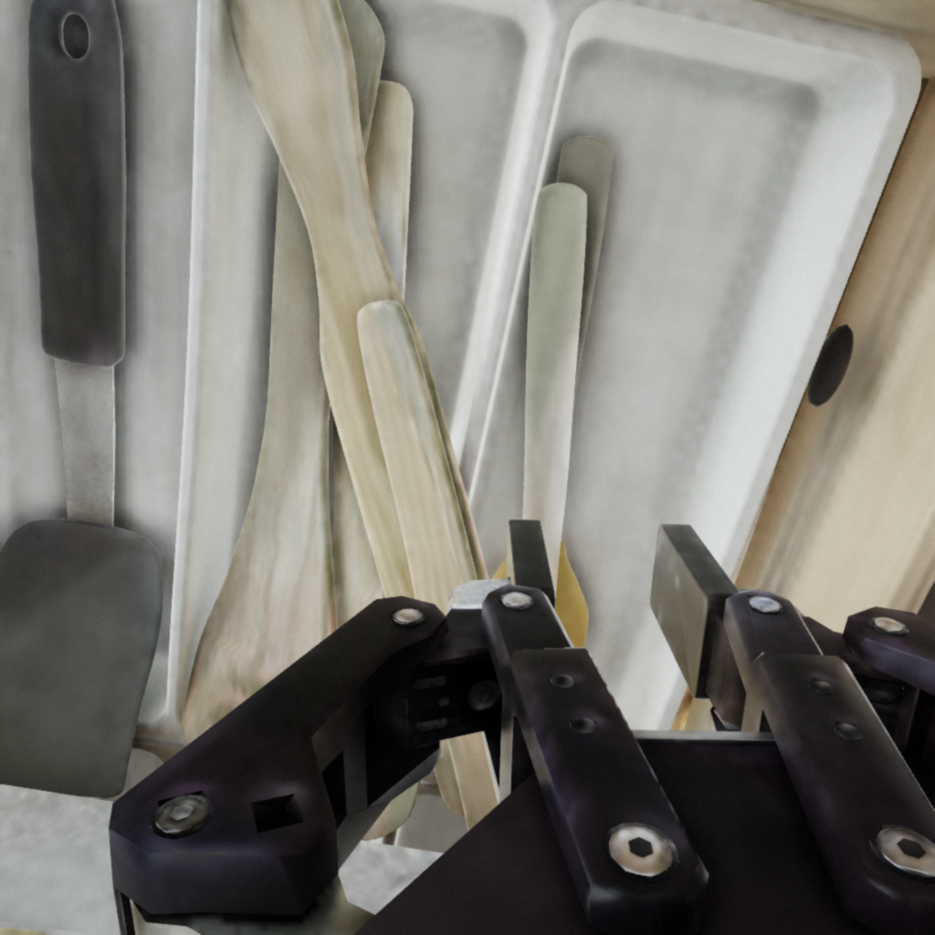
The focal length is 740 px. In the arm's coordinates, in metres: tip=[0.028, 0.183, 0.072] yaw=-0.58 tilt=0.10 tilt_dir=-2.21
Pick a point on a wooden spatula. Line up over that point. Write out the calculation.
Wooden spatula: pixel (430, 568)
Spot straight below the gripper: (553, 422)
Error right in the picture ≈ -0.041 m
Error up in the picture ≈ -0.041 m
Picture right, in the arm's axes = (cos(yaw), sin(yaw)) = (cos(-0.58), sin(-0.58)) = (0.836, -0.548)
Picture up, in the arm's axes = (-sin(yaw), cos(yaw)) = (0.548, 0.836)
Move = error right × picture right + error up × picture up = -0.041 × (0.836, -0.548) + (-0.041) × (0.548, 0.836) = (-0.057, -0.012) m
New position = tip + move = (0.028, 0.183) + (-0.057, -0.012) = (-0.029, 0.171) m
Distance to move = √((-0.057)² + (-0.012)²) = 0.058 m
Lined up already (within 0.02 m)? 0.058 ≥ 0.02, so no
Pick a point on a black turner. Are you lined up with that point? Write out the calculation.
Black turner: pixel (57, 572)
Spot straight below the gripper: (553, 422)
Error right in the picture ≈ -0.188 m
Error up in the picture ≈ -0.067 m
Picture right, in the arm's axes = (cos(yaw), sin(yaw)) = (cos(-0.58), sin(-0.58)) = (0.836, -0.548)
Picture up, in the arm's axes = (-sin(yaw), cos(yaw)) = (0.548, 0.836)
Move = error right × picture right + error up × picture up = -0.188 × (0.836, -0.548) + (-0.067) × (0.548, 0.836) = (-0.194, 0.047) m
New position = tip + move = (0.028, 0.183) + (-0.194, 0.047) = (-0.166, 0.230) m
Distance to move = √((-0.194)² + 0.047²) = 0.200 m
Lined up (within 0.02 m)? 0.200 ≥ 0.02, so no
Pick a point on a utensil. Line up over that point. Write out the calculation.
Utensil: pixel (560, 207)
Spot straight below the gripper: (553, 422)
Error right in the picture ≈ -0.001 m
Error up in the picture ≈ 0.070 m
Picture right, in the arm's axes = (cos(yaw), sin(yaw)) = (cos(-0.58), sin(-0.58)) = (0.836, -0.548)
Picture up, in the arm's axes = (-sin(yaw), cos(yaw)) = (0.548, 0.836)
Move = error right × picture right + error up × picture up = -0.001 × (0.836, -0.548) + 0.070 × (0.548, 0.836) = (0.038, 0.059) m
New position = tip + move = (0.028, 0.183) + (0.038, 0.059) = (0.066, 0.242) m
Distance to move = √(0.038² + 0.059²) = 0.070 m
Lined up already (within 0.02 m)? 0.070 ≥ 0.02, so no
